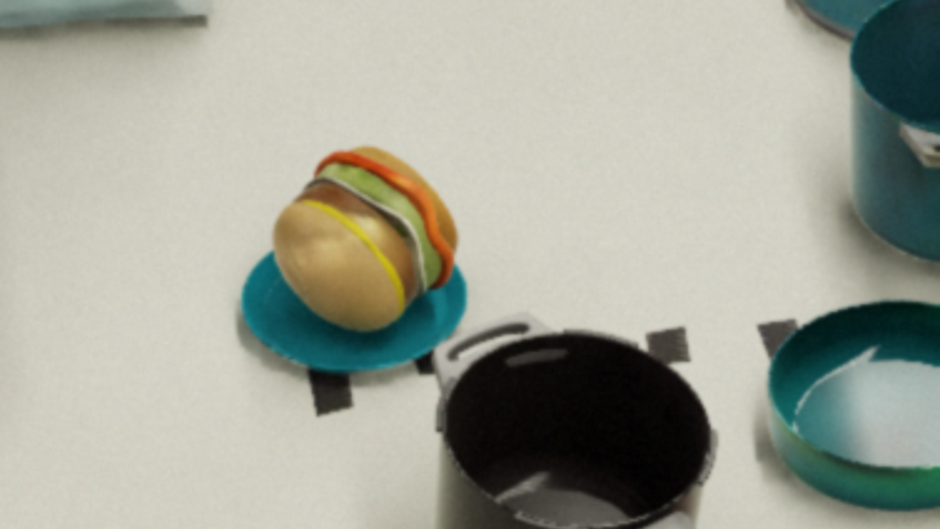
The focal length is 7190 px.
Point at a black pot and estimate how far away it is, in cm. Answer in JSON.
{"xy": [537, 445], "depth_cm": 304.7}
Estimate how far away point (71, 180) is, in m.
3.251
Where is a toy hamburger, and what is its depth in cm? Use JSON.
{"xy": [362, 273], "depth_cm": 310.7}
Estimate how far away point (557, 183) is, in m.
3.230
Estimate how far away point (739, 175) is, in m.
3.227
